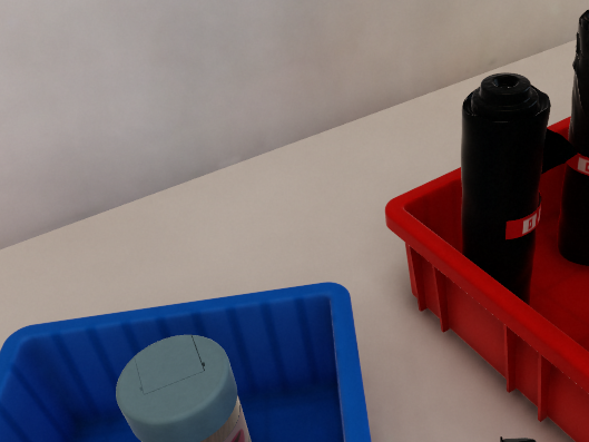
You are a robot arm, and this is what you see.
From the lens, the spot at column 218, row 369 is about 0.290 metres away.
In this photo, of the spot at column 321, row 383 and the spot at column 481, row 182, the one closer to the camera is the spot at column 481, row 182.
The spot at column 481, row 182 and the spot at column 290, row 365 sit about 0.144 metres from each other.
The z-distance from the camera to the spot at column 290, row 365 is 0.363 metres.
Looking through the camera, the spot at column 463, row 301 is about 0.361 metres away.
